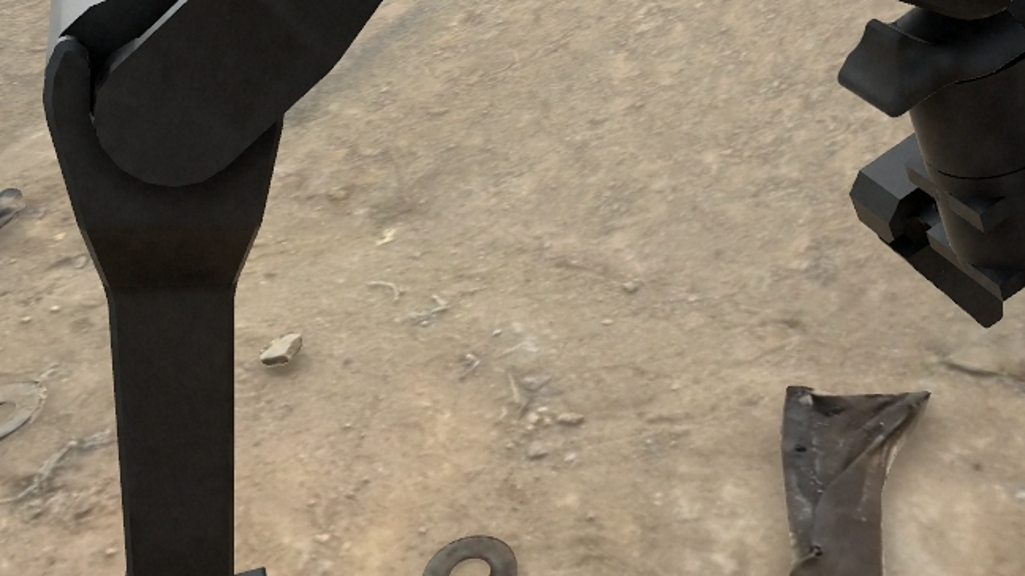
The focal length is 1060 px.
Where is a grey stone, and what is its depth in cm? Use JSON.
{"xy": [290, 347], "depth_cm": 79.0}
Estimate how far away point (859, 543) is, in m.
0.56
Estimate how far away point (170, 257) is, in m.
0.29
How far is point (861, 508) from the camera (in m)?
0.58
